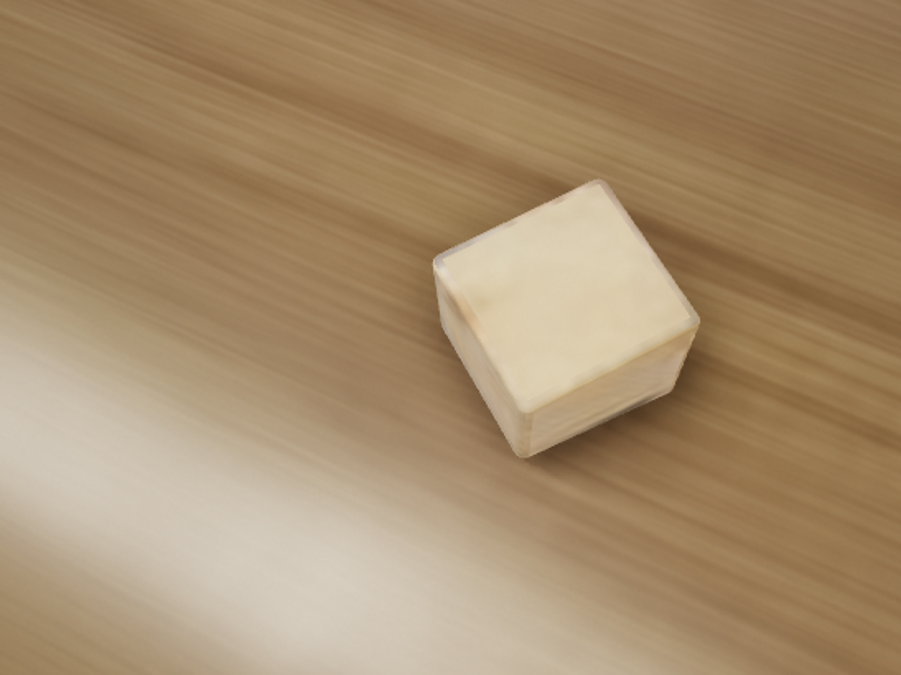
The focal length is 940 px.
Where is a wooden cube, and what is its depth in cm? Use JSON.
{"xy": [564, 313], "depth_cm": 14.1}
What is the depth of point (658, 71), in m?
0.19
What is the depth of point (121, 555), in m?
0.16
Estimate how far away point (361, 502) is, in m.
0.16
